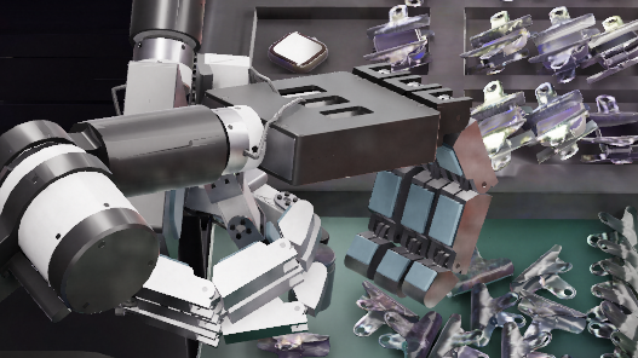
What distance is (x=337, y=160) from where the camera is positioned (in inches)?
57.67

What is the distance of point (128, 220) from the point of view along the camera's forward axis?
1.312m

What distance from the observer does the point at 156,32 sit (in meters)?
1.604

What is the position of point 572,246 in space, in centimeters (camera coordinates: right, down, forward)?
(19.5, 5.2, 179.1)

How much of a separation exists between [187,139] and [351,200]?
409 millimetres

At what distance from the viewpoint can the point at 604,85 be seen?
6.218 feet

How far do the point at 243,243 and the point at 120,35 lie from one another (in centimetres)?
61.4

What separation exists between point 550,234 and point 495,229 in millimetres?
42

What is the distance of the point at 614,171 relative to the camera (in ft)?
5.948

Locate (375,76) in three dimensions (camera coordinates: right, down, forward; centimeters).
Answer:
(3.8, -6.9, 156.1)

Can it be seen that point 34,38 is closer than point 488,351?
No

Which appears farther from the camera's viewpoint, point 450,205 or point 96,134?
point 450,205

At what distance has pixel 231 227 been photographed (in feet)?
5.184

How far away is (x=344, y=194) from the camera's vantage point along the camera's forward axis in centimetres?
181.0

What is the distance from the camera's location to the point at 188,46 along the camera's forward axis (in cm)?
160.2

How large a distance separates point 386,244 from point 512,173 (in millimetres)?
229

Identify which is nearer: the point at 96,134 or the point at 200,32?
the point at 96,134
